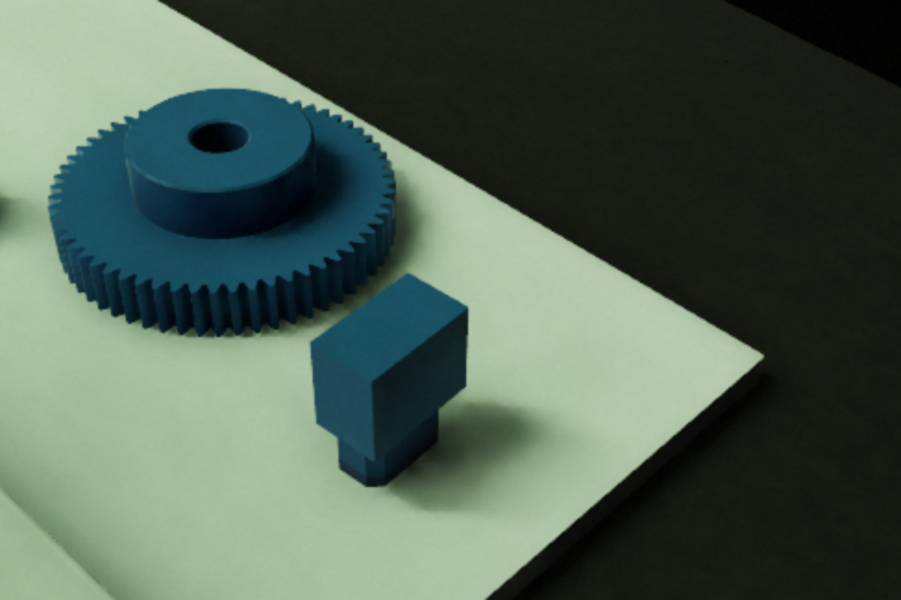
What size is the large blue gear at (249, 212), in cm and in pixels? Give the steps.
Physical size ≈ 6.1 cm
Opposite edges: (49, 212), (395, 212)
Size in pixels = 395 - 49 = 346 px
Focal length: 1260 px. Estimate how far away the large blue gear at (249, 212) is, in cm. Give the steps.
Depth = focal length * physical size / size in pixels = 1260 * 6.1 / 346 = 22.2 cm
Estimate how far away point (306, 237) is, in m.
0.222
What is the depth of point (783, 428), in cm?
21.6
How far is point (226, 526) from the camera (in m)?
0.186
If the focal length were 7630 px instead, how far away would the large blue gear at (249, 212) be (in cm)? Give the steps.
Depth = focal length * physical size / size in pixels = 7630 * 6.1 / 346 = 134.5 cm
